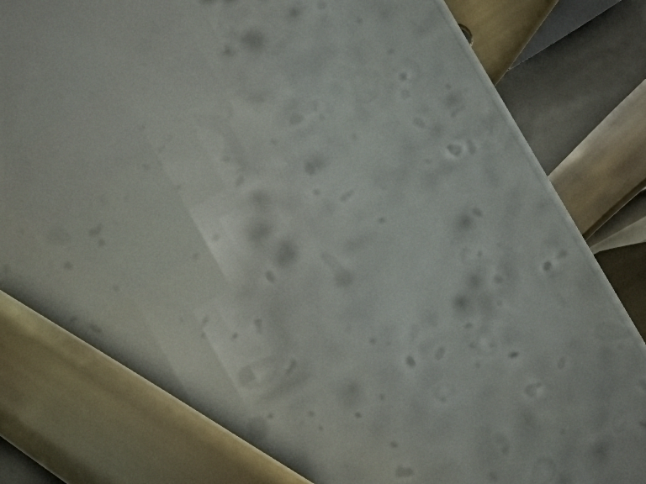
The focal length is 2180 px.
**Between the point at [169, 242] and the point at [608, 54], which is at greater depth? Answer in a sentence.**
The point at [608, 54] is farther.

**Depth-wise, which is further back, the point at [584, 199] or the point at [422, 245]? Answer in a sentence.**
The point at [584, 199], it's more distant.

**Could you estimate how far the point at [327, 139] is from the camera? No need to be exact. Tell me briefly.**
39 cm from the camera.

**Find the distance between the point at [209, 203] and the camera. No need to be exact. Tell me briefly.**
Looks like 39 cm.

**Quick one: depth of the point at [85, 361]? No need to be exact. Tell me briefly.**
About 37 cm.

